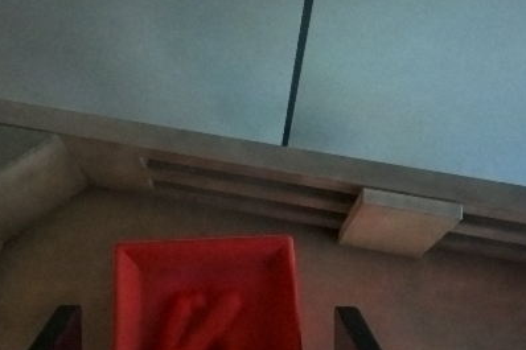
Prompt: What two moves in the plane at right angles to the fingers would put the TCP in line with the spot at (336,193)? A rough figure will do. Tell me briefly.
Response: Roughly 4 cm right and 4 cm up.

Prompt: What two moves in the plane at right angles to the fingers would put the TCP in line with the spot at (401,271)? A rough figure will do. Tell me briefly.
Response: Roughly 7 cm right and 0 cm up.

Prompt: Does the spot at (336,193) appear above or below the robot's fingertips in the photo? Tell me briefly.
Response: The spot at (336,193) appears above the robot's fingertips in the photo.

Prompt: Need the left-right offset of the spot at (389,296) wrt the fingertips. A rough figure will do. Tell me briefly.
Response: 7 cm right or so.

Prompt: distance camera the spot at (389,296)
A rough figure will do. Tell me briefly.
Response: It's about 22 cm away.

